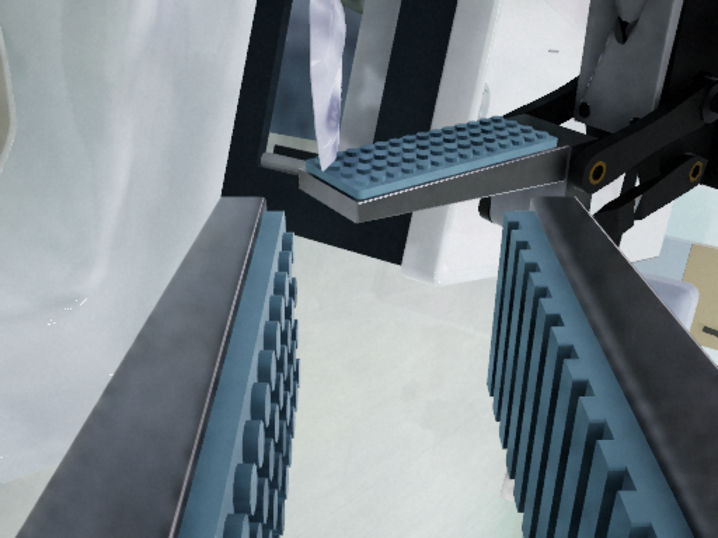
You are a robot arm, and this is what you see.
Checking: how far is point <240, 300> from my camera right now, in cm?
6.1
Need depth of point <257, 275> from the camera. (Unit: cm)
6.5
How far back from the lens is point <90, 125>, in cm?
39.1
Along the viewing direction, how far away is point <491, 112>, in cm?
112.5
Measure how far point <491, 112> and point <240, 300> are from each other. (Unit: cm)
110.9
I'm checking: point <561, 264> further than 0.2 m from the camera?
no
